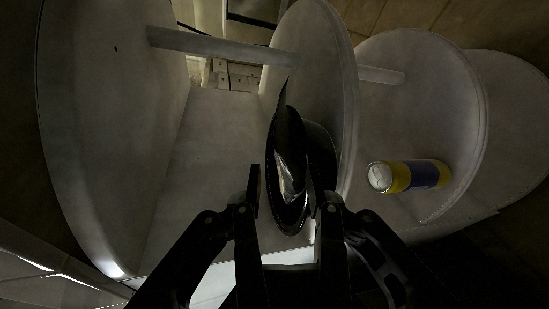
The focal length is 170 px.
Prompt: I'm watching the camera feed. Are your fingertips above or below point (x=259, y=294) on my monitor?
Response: Above.

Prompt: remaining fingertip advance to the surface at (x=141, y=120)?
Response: 101 mm.

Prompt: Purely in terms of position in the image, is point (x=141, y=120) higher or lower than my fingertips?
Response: Higher.

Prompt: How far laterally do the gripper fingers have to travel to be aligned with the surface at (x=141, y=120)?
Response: Left 184 mm.

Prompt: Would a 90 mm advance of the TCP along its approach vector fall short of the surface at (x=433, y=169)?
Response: Yes.

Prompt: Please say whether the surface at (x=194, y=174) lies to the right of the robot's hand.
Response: No.

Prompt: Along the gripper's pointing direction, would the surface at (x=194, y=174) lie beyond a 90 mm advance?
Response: Yes.

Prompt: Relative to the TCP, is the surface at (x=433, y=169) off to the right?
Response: Yes.

